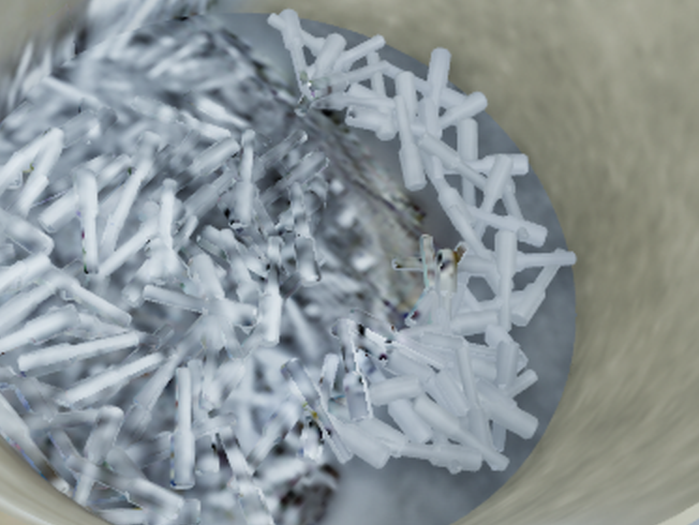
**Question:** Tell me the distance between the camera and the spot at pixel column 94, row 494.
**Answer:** 27.1 cm

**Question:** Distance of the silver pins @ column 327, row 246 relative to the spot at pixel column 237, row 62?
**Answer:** 6.6 cm

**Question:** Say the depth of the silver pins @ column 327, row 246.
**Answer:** 32.5 cm

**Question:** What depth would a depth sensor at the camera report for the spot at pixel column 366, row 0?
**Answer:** 35.5 cm

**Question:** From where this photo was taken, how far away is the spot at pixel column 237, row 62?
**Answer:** 34.8 cm

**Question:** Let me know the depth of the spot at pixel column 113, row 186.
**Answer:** 31.7 cm

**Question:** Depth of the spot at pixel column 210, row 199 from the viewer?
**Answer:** 31.6 cm

